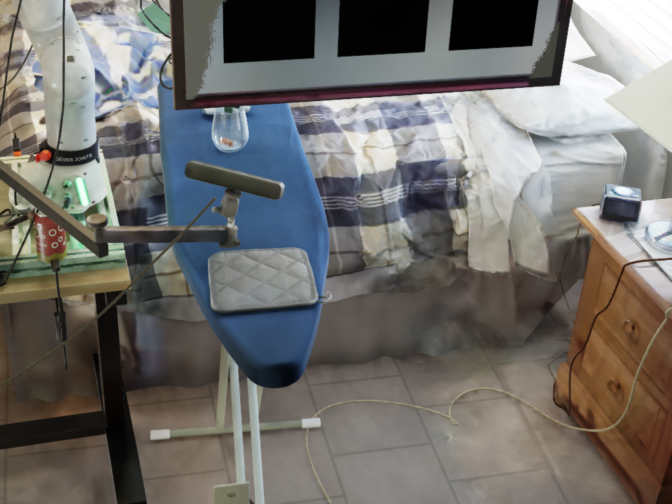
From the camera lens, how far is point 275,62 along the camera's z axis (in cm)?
175.2

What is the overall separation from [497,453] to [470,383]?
0.315 meters

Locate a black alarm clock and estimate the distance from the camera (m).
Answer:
(614, 203), 3.022 m

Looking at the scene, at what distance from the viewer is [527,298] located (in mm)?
3575

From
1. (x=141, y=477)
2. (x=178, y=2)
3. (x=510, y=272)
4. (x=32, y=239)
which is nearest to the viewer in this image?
(x=178, y=2)

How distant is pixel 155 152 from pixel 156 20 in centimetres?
88.1

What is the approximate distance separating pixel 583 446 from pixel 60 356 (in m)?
1.545

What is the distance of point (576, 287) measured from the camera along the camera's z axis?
13.012 ft

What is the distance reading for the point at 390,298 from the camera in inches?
137.07

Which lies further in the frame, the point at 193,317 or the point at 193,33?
the point at 193,317

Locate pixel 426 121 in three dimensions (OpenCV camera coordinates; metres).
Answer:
(0.271, -0.394, 3.378)

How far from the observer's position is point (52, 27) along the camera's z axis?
2.394 meters

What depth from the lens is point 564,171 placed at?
3347 millimetres

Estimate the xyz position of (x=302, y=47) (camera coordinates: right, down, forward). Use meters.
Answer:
(-0.053, -0.318, 1.749)

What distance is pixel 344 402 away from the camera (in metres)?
3.371

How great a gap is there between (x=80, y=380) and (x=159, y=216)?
0.590 metres

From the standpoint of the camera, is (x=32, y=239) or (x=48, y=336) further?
(x=48, y=336)

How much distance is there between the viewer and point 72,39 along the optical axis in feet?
8.031
